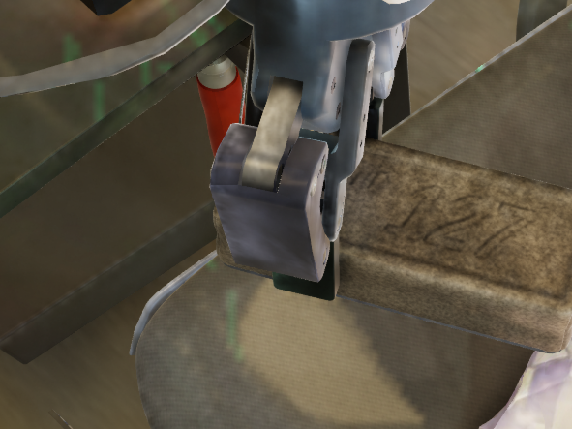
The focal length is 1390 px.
**Let me know the depth of the whiteboard eraser seen at (523, 229).**
Around 0.46 m.

**Estimate how far the whiteboard eraser seen at (523, 229) lies from point (477, 31) in the physical scene.**
Around 1.21 m.

**Need to know if point (119, 260) is further from the camera than point (446, 375).**
Yes.

**Please report the distance between the lens and point (28, 341).**
Around 1.35 m.

**Please compute the straight-line distance between point (28, 341) and point (446, 375).**
Around 0.84 m.

